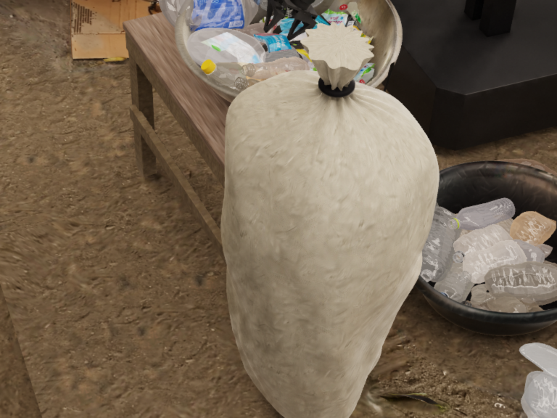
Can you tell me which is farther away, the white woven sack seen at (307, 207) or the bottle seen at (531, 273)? The bottle.
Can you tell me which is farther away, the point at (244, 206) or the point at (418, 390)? The point at (418, 390).
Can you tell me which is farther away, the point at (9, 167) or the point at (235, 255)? The point at (9, 167).
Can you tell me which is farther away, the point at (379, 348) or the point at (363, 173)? The point at (379, 348).
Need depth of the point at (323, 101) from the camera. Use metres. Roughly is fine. 2.3 m.
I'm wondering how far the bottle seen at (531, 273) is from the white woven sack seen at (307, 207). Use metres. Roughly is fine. 0.9 m.
